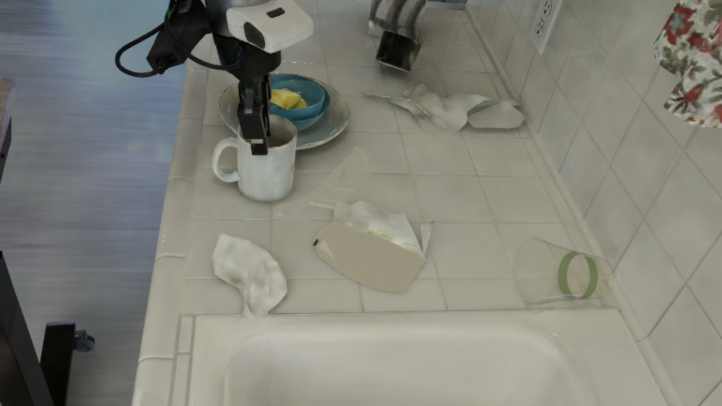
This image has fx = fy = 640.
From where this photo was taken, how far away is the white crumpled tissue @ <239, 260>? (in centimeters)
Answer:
About 81.1 cm.
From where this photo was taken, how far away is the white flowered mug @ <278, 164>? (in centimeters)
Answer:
About 89.5 cm.
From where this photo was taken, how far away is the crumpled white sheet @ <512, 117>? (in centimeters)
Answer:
About 117.1 cm.
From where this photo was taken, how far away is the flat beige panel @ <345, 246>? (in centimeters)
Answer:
About 88.6 cm.
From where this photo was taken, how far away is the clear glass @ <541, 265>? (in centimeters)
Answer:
About 88.1 cm.
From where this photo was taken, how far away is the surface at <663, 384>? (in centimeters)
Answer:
About 78.3 cm.
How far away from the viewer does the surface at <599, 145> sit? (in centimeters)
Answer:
94.8 cm from the camera.
